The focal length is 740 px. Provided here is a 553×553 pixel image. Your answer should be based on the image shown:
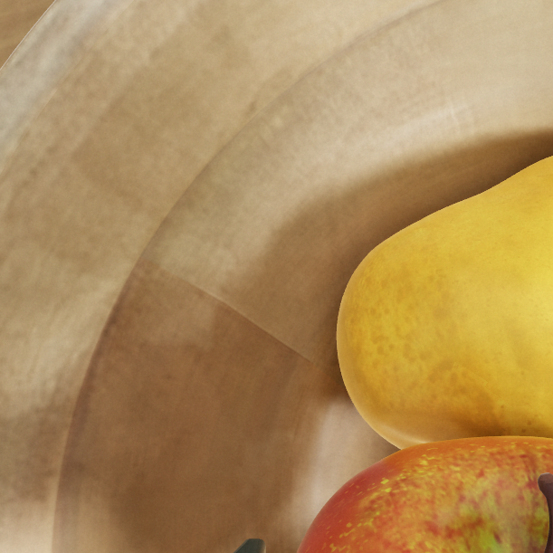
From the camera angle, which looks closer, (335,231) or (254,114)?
(254,114)

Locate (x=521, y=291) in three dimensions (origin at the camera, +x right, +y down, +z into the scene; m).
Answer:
(0.046, 0.003, 0.138)

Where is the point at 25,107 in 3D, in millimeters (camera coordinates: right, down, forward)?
(-41, -28, 122)

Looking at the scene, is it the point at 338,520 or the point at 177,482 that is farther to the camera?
the point at 177,482

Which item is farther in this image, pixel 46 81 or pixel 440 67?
pixel 440 67

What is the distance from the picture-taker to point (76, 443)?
156 millimetres

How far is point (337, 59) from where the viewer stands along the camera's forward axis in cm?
15.6

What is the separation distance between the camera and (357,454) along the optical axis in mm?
204

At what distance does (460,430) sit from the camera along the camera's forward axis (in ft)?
0.476

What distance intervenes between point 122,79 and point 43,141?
0.058 ft

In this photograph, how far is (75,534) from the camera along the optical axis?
0.517ft

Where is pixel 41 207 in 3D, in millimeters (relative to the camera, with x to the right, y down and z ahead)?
(-42, -12, 132)

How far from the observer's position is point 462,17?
0.160 metres

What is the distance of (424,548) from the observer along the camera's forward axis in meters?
0.103

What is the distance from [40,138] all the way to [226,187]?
46 millimetres

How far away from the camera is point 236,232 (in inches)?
6.65

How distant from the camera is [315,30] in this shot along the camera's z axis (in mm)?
149

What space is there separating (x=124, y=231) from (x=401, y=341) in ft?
0.195

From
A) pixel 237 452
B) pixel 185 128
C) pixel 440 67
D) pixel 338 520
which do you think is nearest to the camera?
pixel 338 520

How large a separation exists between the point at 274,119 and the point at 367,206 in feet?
0.125

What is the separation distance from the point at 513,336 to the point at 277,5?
0.250 ft

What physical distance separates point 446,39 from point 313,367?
8.8 cm

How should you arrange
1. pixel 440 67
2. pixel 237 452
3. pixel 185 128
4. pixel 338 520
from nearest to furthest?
pixel 338 520 → pixel 185 128 → pixel 440 67 → pixel 237 452
